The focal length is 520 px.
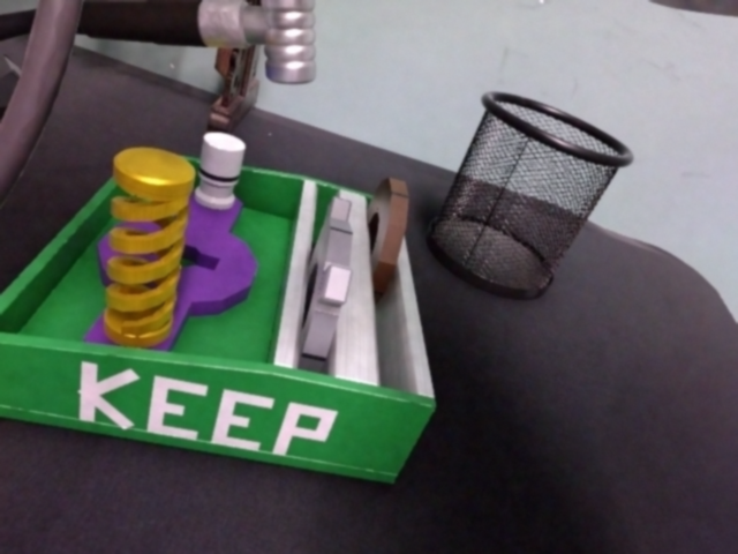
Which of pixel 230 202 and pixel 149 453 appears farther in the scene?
pixel 230 202

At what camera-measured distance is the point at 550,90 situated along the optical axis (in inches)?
17.04

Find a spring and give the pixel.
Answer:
(160, 177)

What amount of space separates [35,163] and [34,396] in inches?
6.71

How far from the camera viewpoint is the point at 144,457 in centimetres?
15.8

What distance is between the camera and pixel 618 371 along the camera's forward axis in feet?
0.935

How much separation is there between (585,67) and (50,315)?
1.367 feet

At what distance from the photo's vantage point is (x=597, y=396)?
0.259 metres

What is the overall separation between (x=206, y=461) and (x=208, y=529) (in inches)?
0.87

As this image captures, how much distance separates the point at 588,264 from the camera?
0.396 metres

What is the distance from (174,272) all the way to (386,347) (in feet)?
0.269

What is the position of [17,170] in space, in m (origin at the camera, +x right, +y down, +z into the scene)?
(-0.034, -0.010, 0.051)

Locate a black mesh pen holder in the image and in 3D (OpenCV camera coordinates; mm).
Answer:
[481, 268], at (68, -5, 318)

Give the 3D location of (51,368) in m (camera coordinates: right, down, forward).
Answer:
(-0.087, 0.025, 0.143)

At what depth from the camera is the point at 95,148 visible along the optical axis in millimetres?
302

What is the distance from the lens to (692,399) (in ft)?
0.935

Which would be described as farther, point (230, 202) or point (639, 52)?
point (639, 52)

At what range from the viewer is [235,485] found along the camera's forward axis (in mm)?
160

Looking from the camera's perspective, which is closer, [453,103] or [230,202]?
[230,202]
